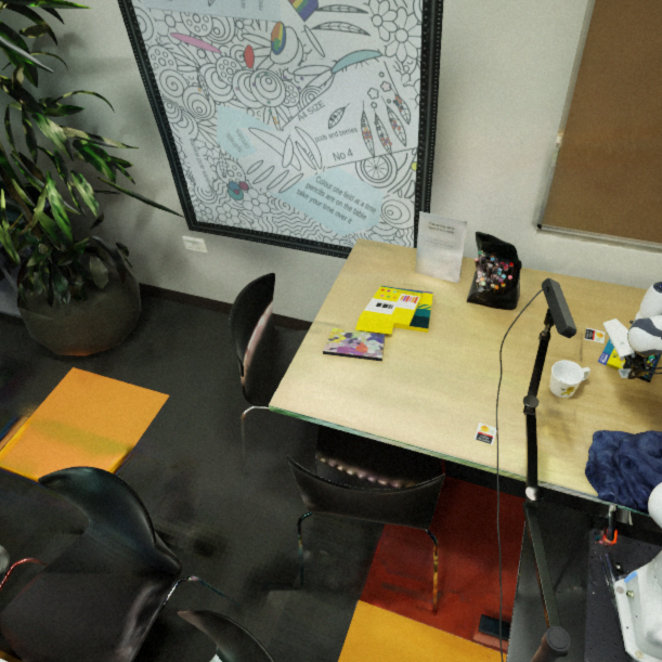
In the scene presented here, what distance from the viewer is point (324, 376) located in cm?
196.1

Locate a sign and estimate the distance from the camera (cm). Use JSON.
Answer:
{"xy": [440, 255], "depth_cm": 217.7}

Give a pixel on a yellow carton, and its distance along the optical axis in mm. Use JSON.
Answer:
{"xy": [384, 313], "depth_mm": 2106}

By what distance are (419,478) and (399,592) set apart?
509mm

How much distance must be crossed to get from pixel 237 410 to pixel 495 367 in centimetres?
136.5

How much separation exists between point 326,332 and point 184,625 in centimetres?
122.1

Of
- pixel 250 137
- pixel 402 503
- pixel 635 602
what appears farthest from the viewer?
pixel 250 137

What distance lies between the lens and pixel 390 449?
2100 millimetres

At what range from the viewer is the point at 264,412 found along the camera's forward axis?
9.175 ft

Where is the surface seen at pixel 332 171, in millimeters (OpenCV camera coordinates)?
(5, -633, 2302)

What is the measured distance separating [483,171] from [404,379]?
2.666ft

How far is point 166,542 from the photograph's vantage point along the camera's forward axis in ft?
7.826

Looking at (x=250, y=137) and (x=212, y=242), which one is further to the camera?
(x=212, y=242)

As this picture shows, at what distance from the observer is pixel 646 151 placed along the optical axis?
1815 mm

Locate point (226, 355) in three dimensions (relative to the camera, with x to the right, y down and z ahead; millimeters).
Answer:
(-551, 132, 3066)

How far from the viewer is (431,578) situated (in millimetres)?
2202

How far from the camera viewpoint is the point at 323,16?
6.158ft

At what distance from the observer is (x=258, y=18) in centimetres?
195.9

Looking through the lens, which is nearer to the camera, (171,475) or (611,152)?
(611,152)

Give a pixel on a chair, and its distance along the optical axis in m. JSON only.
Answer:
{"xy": [113, 560], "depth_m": 1.915}

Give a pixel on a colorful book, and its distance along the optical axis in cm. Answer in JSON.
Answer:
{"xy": [368, 350], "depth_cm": 200.2}
